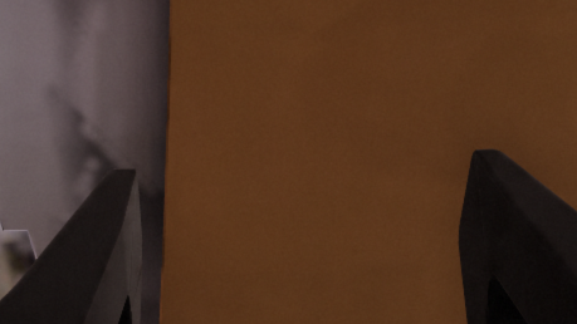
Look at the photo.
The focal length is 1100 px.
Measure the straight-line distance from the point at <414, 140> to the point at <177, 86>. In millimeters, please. That's roughly 38 mm.
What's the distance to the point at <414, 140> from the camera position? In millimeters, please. Maybe 175 mm.
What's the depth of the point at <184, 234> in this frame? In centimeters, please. Maybe 17.7 cm.
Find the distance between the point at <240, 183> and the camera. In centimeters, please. It's 17.5 cm away.
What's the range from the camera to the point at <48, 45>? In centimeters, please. 18.5 cm.
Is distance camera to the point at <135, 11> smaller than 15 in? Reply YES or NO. YES
